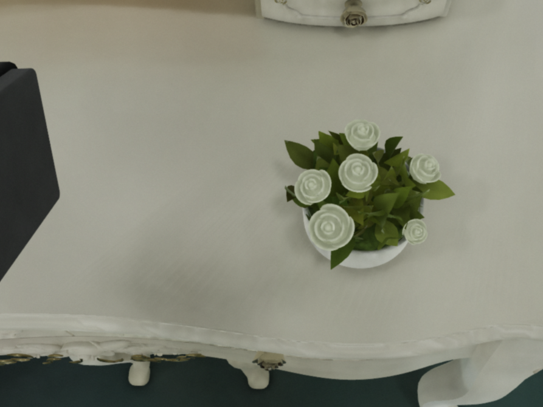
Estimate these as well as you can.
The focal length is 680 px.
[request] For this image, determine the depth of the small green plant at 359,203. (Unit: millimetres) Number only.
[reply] 477
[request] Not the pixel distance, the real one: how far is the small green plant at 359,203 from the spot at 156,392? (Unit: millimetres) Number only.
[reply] 916
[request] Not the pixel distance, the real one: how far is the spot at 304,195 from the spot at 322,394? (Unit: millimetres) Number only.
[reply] 898
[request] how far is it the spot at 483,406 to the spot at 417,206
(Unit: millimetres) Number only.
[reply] 895
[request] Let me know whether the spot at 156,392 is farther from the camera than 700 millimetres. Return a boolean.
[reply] True
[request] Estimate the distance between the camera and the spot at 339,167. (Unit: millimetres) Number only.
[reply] 449
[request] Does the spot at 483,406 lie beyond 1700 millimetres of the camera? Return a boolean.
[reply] False
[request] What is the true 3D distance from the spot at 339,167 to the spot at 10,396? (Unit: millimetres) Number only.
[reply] 1065
